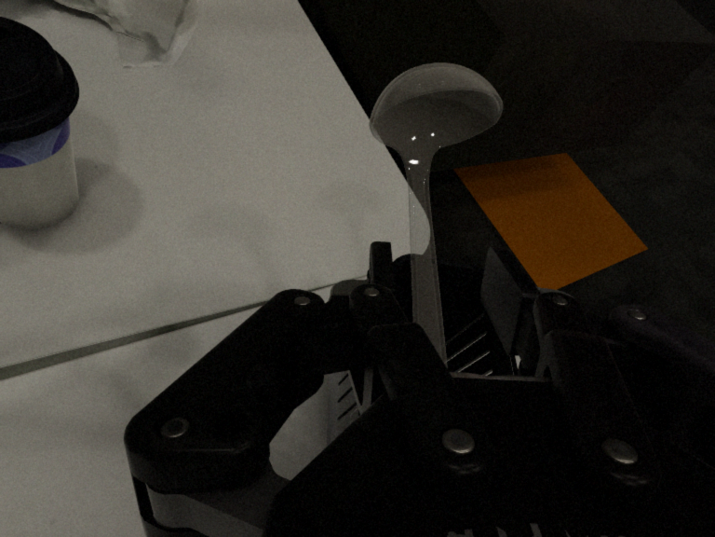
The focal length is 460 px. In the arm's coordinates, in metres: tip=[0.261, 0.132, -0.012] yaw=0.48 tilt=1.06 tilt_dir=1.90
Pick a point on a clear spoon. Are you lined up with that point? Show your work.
Clear spoon: at (447, 110)
Going straight down, the gripper lands at: (393, 318)
Error right in the image ≈ 0.010 m
Error up in the image ≈ 0.093 m
Image right, in the arm's axes = (cos(yaw), sin(yaw)) = (cos(0.48), sin(0.48)) = (0.887, 0.462)
Image up, in the arm's axes = (-sin(yaw), cos(yaw)) = (-0.462, 0.887)
Move = error right × image right + error up × image up = 0.010 × (0.887, 0.462) + 0.093 × (-0.462, 0.887) = (-0.034, 0.087) m
Target = tip + move = (0.261, 0.132) + (-0.034, 0.087) = (0.227, 0.219) m
Distance to move = √((-0.034)² + 0.087²) = 0.093 m
Lined up (within 0.02 m)? 0.093 ≥ 0.02, so no
